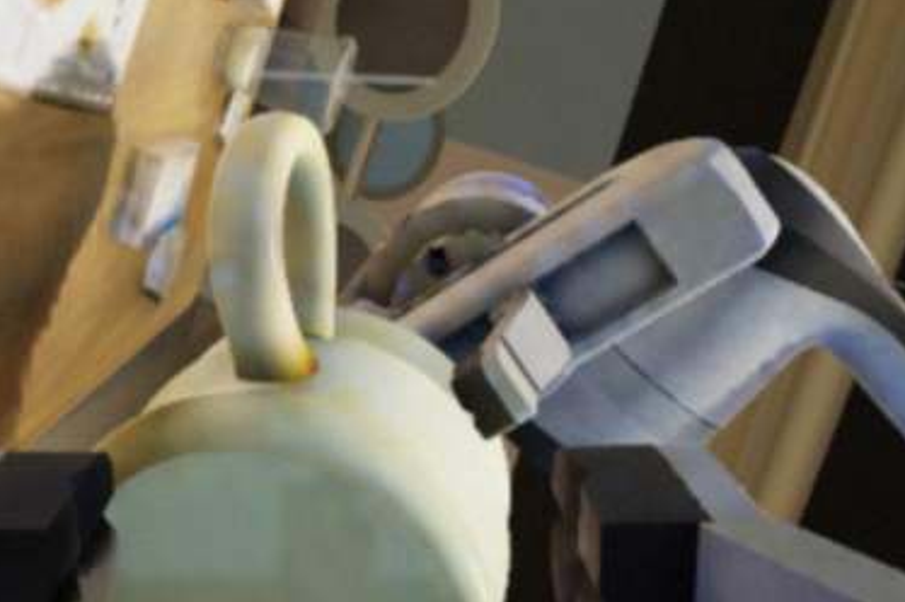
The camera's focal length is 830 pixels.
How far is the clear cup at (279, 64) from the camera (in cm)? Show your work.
Physical size ≈ 10.2 cm
Endpoints: (223, 46), (326, 80)
Size in pixels = √((326 - 223)² + (80 - 46)²) = 108 px
Distance = focal length × physical size / size in pixels = 830 × 10.2 / 108 = 78.4 cm
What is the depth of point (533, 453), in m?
0.397
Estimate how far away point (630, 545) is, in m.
0.070
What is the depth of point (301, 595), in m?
0.159
